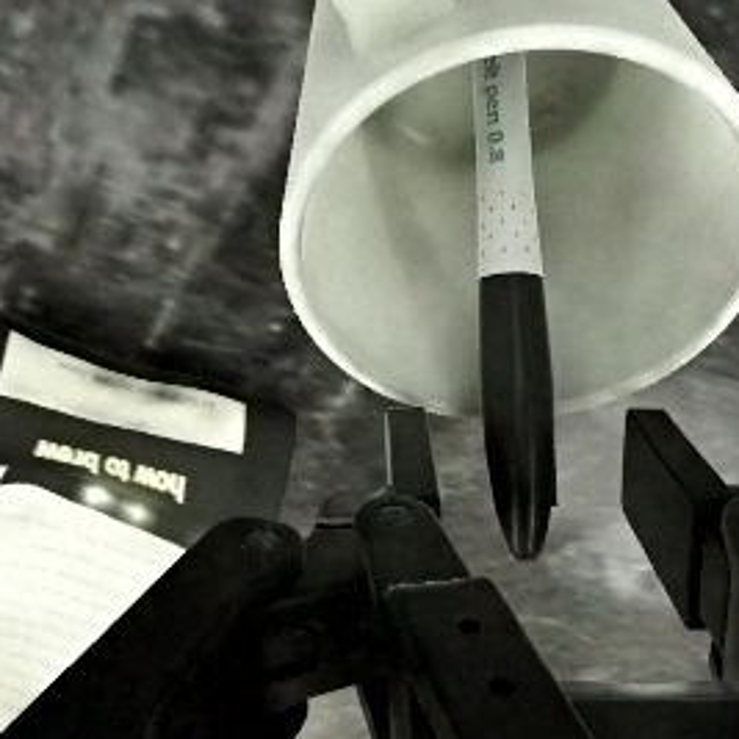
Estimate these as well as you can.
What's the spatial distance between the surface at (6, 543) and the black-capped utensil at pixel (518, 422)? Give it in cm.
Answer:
16.6 centimeters
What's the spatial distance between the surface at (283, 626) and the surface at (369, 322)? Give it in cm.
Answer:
6.8 centimeters
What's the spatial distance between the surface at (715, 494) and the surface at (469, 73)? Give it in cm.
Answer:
12.3 centimeters
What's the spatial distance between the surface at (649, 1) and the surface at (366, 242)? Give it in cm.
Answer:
7.7 centimeters
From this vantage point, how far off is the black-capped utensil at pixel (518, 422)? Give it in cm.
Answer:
15.3 centimeters
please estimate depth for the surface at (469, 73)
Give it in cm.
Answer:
20.8 centimeters
